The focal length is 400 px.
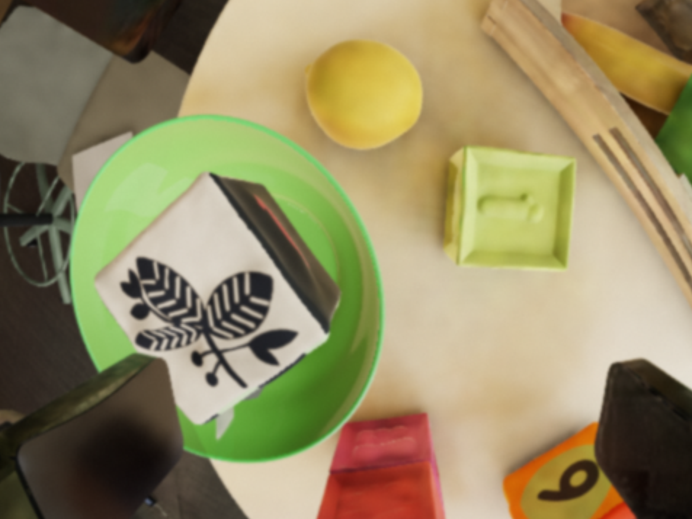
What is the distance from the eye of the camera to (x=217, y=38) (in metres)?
0.225

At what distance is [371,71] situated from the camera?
0.543 ft

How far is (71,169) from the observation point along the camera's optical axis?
37.91 inches

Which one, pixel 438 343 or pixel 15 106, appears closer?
pixel 438 343

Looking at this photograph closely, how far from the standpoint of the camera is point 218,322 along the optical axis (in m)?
0.141

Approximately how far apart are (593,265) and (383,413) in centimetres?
16.1

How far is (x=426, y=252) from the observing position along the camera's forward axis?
22.2 cm

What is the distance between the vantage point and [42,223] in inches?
49.09

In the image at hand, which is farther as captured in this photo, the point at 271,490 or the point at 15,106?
the point at 15,106

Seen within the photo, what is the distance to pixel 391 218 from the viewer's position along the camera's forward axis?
0.223m

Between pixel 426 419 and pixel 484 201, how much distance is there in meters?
0.138

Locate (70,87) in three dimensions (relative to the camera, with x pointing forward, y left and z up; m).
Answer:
(0.854, 0.793, 0.438)

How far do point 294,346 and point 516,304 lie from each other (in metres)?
0.142

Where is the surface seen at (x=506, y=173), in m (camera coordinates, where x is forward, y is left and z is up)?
(0.162, -0.071, 0.038)

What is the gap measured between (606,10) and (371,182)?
0.196 meters

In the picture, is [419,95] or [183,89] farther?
[183,89]

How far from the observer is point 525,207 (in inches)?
6.34
